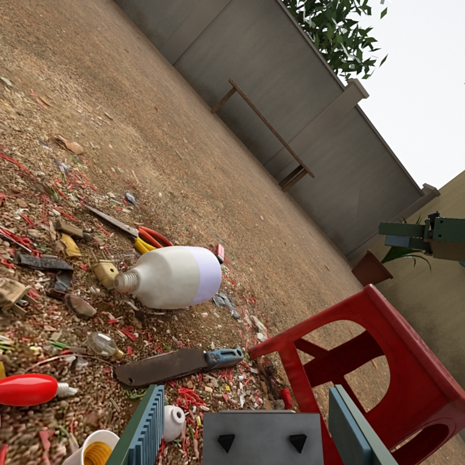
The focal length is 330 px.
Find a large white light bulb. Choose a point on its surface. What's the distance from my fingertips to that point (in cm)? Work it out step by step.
Where the fingertips would meet: pixel (245, 407), depth ~ 17.3 cm
Large white light bulb: pixel (156, 282), depth ~ 44.7 cm
Forward = object depth - fingertip depth = 44.7 - 17.3 = 27.4 cm
Right of the fingertips ~ -10.9 cm
Down from the fingertips ~ -2.4 cm
Distance = sqrt(forward**2 + right**2 + down**2) = sqrt(27.4**2 + (-10.9)**2 + (-2.4)**2) = 29.6 cm
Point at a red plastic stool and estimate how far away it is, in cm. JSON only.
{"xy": [407, 404], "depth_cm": 43.5}
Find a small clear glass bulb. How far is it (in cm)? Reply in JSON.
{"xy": [103, 347], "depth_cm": 35.7}
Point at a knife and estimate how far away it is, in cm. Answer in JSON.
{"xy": [170, 366], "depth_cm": 43.0}
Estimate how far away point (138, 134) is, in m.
1.05
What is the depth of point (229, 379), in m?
0.52
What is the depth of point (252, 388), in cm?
56.1
